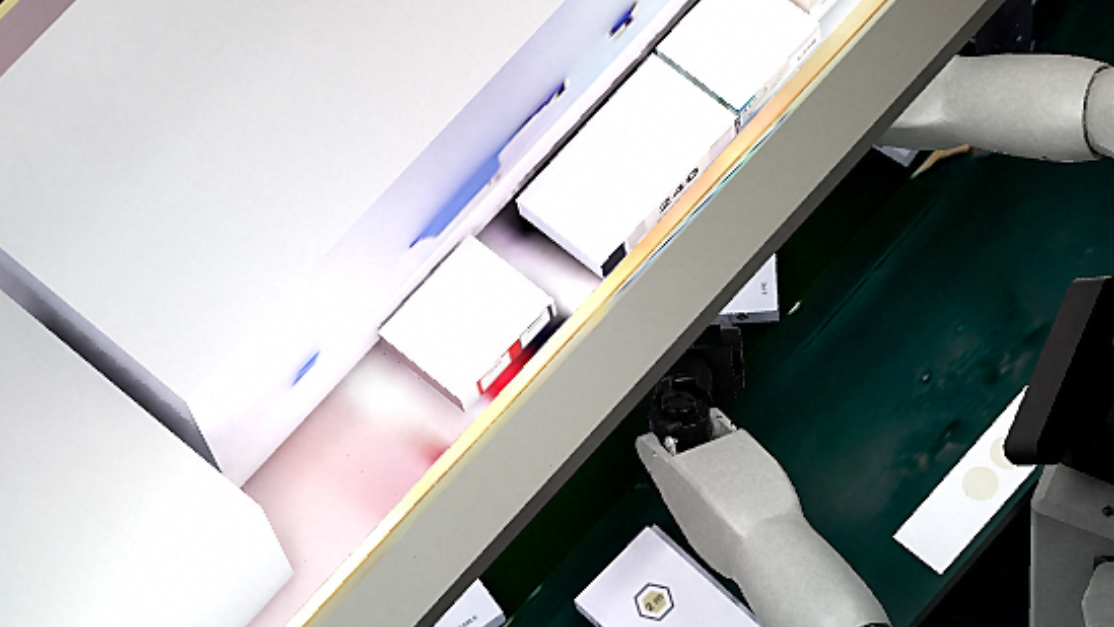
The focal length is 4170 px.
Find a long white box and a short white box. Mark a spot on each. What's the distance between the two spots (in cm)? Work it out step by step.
Long white box: at (662, 104), depth: about 397.8 cm
Short white box: at (731, 61), depth: about 398.4 cm
Gap across the image: about 7.8 cm
Depth gap = 398.4 - 397.8 = 0.6 cm
Total distance = sqrt(gap across the image^2 + depth gap^2) = sqrt(7.8^2 + 0.6^2) = 7.8 cm
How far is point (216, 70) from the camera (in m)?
3.800
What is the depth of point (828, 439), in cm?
438.3
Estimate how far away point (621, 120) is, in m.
3.975
